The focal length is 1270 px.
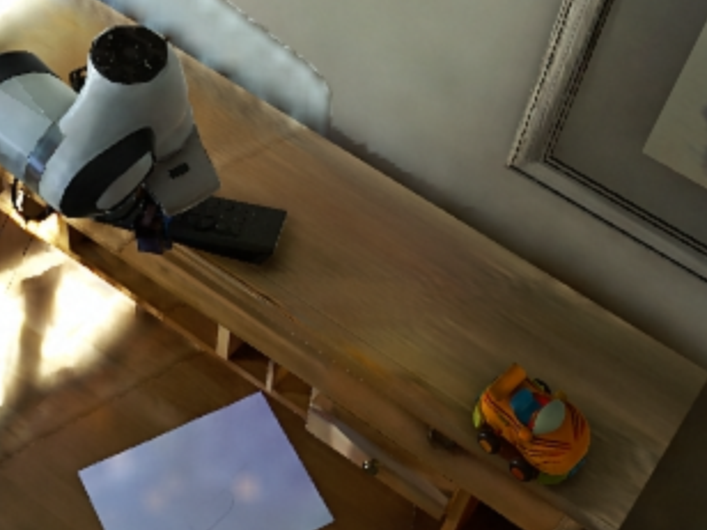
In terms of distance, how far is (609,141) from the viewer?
1.310 m

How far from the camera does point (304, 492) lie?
1.751 meters

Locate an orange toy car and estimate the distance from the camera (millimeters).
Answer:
(547, 432), 1302 millimeters

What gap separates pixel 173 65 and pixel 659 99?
0.470m

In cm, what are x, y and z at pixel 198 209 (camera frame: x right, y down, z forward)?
(-17.7, -6.3, 144.3)

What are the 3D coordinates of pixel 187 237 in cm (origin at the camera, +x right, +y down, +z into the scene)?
(-18.9, -3.2, 143.6)

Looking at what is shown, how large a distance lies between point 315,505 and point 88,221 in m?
0.514

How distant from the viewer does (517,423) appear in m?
1.315

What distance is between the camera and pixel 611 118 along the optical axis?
1285mm

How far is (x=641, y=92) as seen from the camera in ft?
4.064

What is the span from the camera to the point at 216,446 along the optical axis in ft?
5.814

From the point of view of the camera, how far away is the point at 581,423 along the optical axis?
4.332 ft

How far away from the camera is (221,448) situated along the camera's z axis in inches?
69.73
